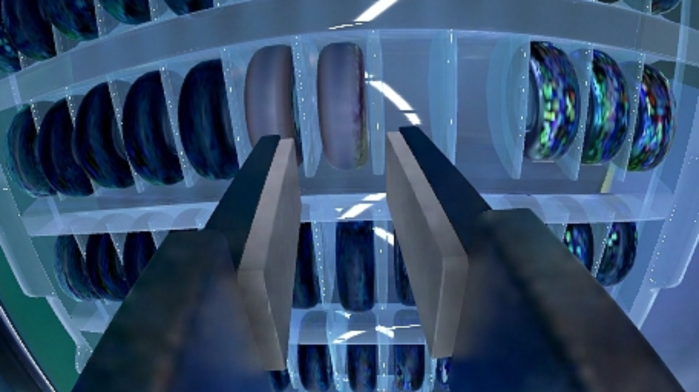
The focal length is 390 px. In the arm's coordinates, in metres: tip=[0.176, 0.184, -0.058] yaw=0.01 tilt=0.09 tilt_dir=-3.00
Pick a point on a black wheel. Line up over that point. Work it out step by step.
Black wheel: at (344, 68)
Going straight down, the gripper lands at: (347, 133)
Gap right in the image ~ -0.001 m
Gap up in the image ~ 0.018 m
Image right, in the arm's axes = (cos(yaw), sin(yaw)) = (cos(0.01), sin(0.01)) = (1.000, 0.010)
Image up, in the arm's axes = (-sin(yaw), cos(yaw)) = (-0.010, 1.000)
Move = gap right * image right + gap up * image up = -0.001 * (1.000, 0.010) + 0.018 * (-0.010, 1.000) = (-0.001, 0.018) m
Goal = tip + move = (0.176, 0.184) + (-0.001, 0.018) = (0.175, 0.202) m
Distance to move = sqrt((-0.001)**2 + 0.018**2) = 0.018 m
Already lined up (within 0.02 m)? 0.018 < 0.02, so yes
